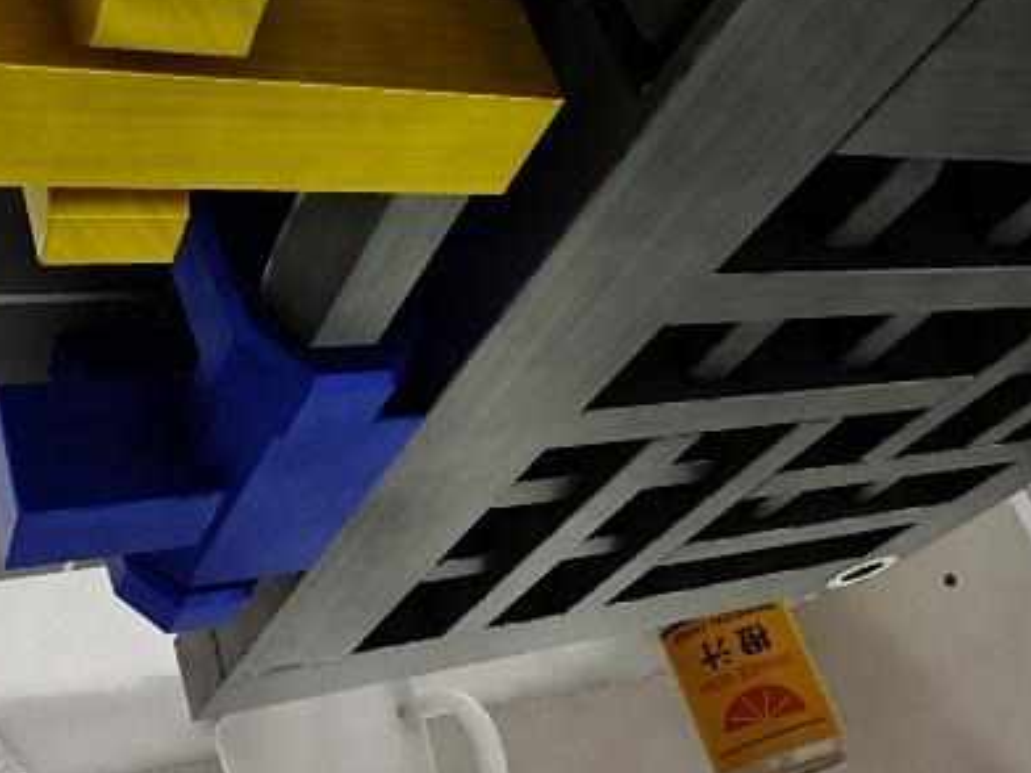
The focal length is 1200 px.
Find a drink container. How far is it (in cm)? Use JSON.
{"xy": [750, 658], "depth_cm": 56.9}
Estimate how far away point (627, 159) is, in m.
0.086
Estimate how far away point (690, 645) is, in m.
0.584
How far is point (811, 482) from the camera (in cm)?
17.8
